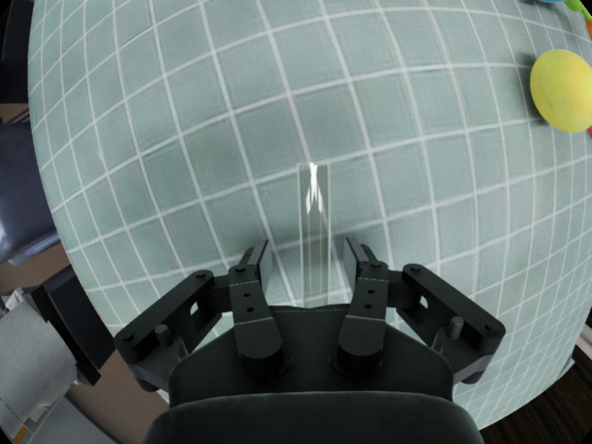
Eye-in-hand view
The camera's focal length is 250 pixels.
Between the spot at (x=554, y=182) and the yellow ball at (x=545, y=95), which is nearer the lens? the yellow ball at (x=545, y=95)
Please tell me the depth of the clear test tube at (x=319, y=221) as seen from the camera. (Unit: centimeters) around 14.2 centimeters
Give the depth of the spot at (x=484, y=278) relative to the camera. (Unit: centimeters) around 17.1 centimeters
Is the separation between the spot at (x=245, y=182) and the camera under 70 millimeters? no
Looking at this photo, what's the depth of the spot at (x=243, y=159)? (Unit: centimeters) around 15.2 centimeters
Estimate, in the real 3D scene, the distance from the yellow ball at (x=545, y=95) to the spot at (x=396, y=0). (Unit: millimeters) around 125 millimeters
